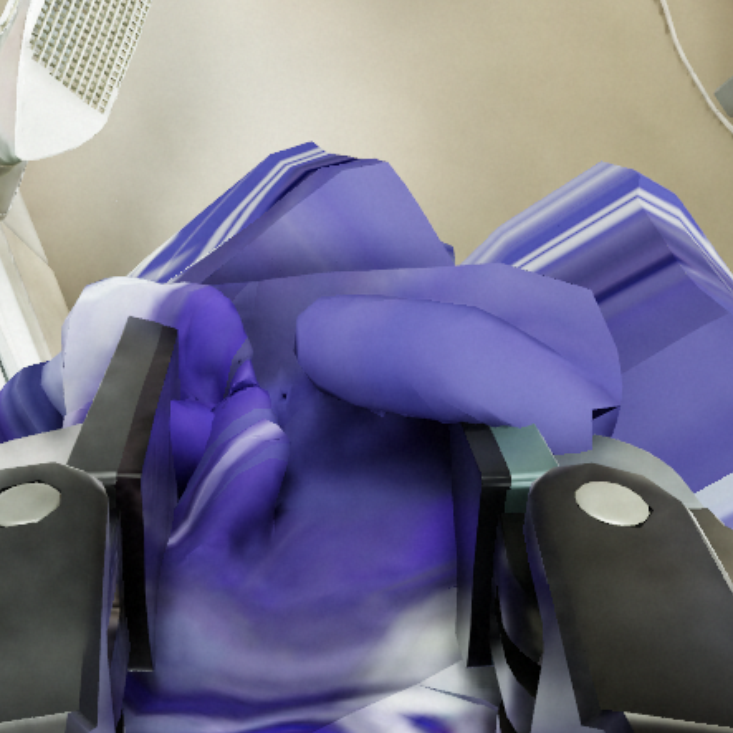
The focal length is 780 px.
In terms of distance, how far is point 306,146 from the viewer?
167 mm

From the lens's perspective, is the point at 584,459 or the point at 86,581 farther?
the point at 584,459

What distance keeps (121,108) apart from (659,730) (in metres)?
1.419

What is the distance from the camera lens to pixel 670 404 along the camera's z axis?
0.400ft

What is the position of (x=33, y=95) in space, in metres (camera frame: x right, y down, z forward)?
(-0.340, -0.277, 0.745)

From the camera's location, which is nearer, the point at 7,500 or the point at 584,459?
the point at 7,500

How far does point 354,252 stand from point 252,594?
54mm

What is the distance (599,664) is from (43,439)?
52 mm

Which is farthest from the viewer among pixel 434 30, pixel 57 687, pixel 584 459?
pixel 434 30

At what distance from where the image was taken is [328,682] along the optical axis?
0.080 metres

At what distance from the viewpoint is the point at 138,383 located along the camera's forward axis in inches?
3.06

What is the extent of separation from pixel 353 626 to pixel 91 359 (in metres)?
0.044

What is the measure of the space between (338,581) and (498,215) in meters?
1.342

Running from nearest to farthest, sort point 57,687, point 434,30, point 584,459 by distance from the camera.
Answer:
point 57,687
point 584,459
point 434,30

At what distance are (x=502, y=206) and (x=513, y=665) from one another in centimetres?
135.9

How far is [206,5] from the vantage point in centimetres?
134.9

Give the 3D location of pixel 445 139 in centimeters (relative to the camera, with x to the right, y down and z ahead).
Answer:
(13.8, -40.2, 137.6)

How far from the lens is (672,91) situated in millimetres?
1446

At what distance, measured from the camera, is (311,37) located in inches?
53.87

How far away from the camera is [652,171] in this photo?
1420mm

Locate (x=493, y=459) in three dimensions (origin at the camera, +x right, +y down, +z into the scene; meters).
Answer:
(0.011, 0.008, 0.070)

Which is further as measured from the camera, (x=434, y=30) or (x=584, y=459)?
(x=434, y=30)

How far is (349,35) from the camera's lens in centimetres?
137.8
